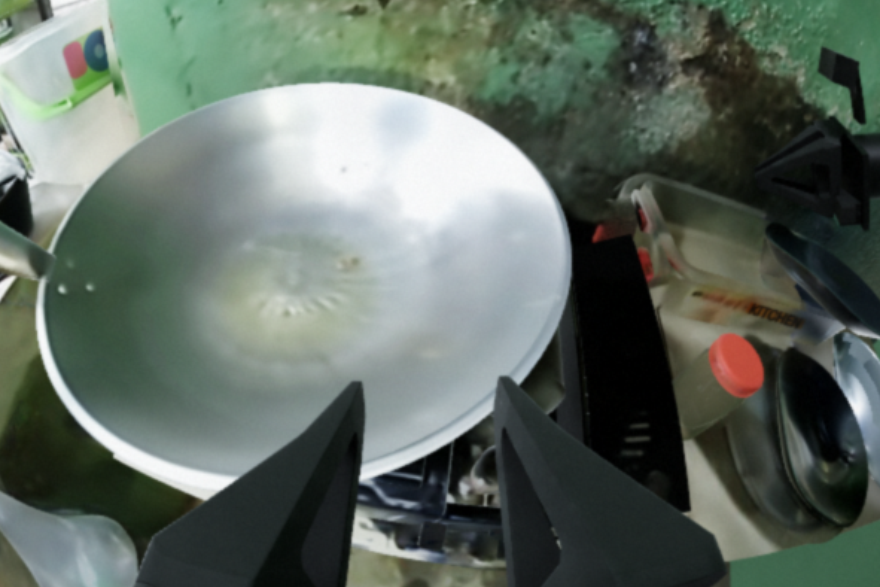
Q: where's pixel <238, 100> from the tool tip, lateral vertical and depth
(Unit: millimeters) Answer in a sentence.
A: The TCP reaches pixel <238, 100> after a tool-frame translation of 170 mm left, 76 mm up and 264 mm forward.
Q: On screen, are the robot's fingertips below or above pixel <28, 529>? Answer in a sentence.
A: The robot's fingertips appear above pixel <28, 529> in the frame.
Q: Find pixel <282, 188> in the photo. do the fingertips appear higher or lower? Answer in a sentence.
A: The fingertips are lower in the photo.
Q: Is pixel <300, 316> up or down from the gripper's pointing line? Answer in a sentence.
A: To aim directly at pixel <300, 316>, the end effector must shift, in its own frame, down.
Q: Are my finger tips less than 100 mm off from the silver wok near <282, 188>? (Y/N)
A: N
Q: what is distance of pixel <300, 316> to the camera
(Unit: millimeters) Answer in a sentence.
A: Along the camera's viewing axis, pixel <300, 316> is 268 mm out.
